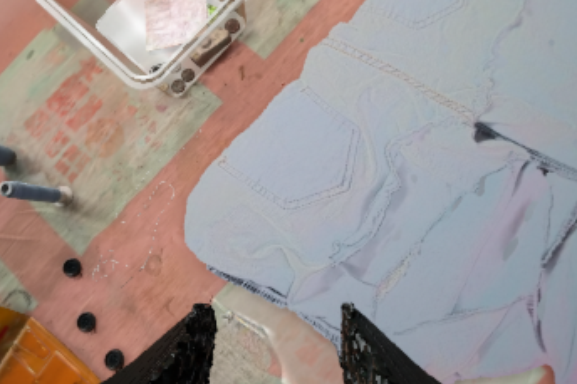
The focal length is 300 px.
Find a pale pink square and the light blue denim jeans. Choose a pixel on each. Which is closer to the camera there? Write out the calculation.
Pale pink square: at (166, 17), depth ≈ 35.3 cm
Light blue denim jeans: at (525, 69), depth ≈ 29.2 cm
Comparison: 29.2 < 35.3
Answer: light blue denim jeans
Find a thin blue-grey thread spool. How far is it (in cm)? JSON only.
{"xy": [52, 195], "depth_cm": 31.4}
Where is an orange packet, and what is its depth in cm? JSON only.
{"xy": [19, 381], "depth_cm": 30.2}
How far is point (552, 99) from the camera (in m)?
0.285
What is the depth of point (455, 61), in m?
0.302
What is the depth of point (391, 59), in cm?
31.0
